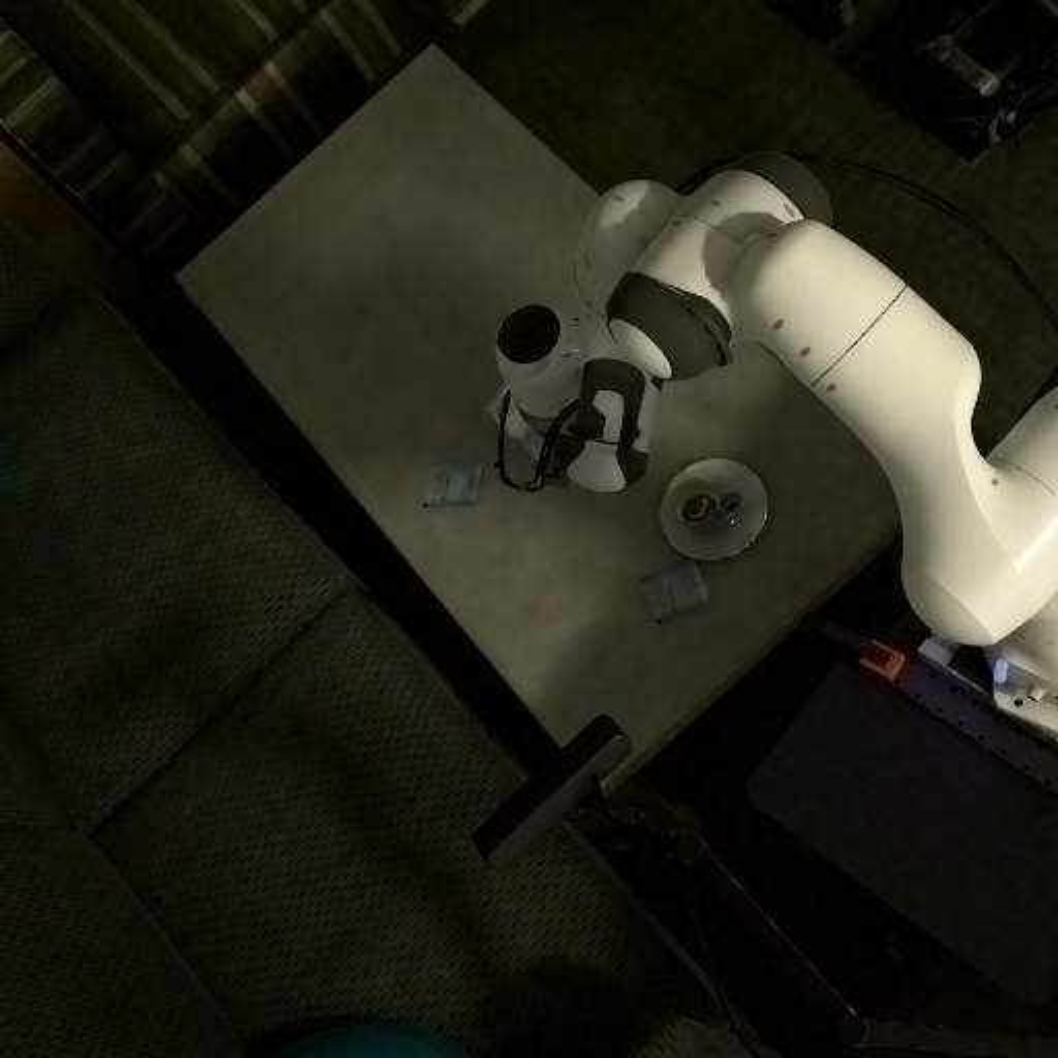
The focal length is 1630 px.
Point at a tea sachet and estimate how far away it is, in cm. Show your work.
Pixel: (670, 587)
Edge pixels: (646, 602), (702, 580)
Size in pixels = sqrt((702 - 646)^2 + (602 - 580)^2) = 60 px
Physical size ≈ 7.8 cm
Depth = focal length * physical size / size in pixels = 1630 * 7.8 / 60 = 211.9 cm
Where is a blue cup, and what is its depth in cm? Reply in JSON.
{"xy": [691, 499], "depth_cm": 211.2}
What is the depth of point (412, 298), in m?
2.410
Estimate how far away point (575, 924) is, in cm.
200.8
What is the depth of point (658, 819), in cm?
226.7
